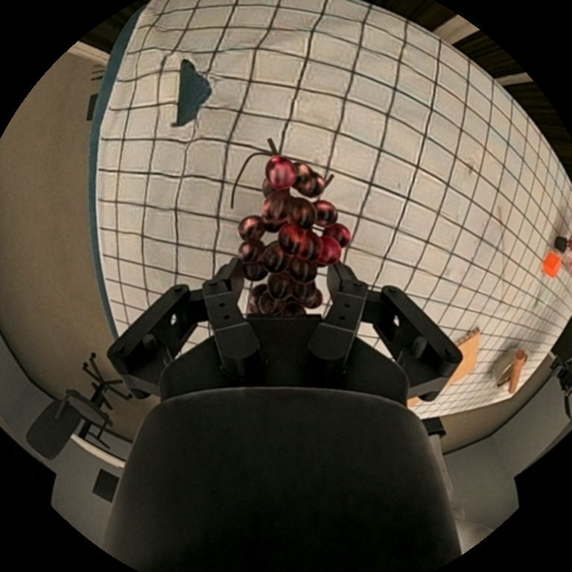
For my depth test, please say which of the point at (x=289, y=336) and the wooden stick at (x=513, y=382) is the farther object.
the wooden stick at (x=513, y=382)
What's the distance to the point at (x=257, y=114) from the camera position (centimeters)?
16.6 centimeters
Is the point at (x=377, y=125) set back farther from the camera than the point at (x=304, y=334)? (Y/N)
Y
need distance the point at (x=289, y=336) to the wooden stick at (x=513, y=382)
Use centimeters.
66.6 centimeters
From where this photo was taken, how far away is the point at (x=129, y=185) (centimeters)?
19.2 centimeters
What's the range from the camera to the point at (x=122, y=125) (centimeters)?
15.6 centimeters
Next, the distance between the point at (x=122, y=125) and the point at (x=257, y=114). Use centimeters.
16.1 centimeters
